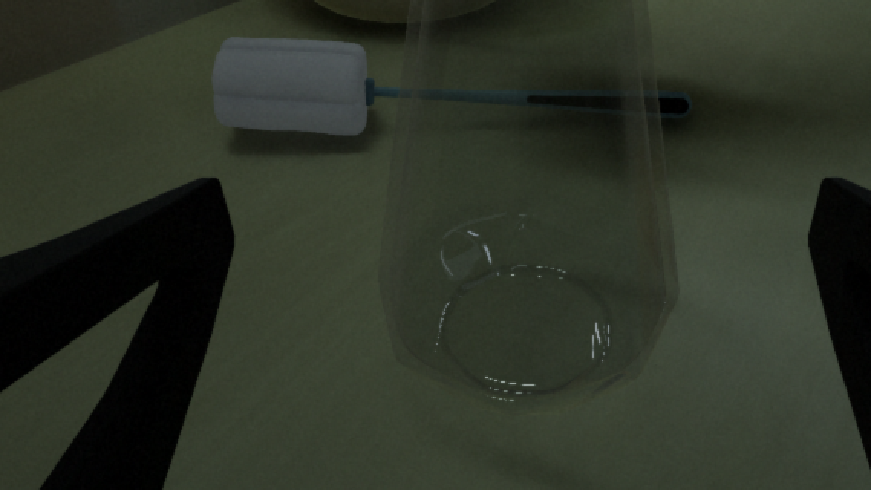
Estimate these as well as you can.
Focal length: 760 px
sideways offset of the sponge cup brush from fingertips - left by 120 millimeters
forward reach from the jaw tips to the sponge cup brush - 232 millimeters
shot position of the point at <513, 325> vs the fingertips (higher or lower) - lower
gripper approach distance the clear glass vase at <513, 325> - 54 millimeters
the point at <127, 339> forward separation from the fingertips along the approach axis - 102 millimeters
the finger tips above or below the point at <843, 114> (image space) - below
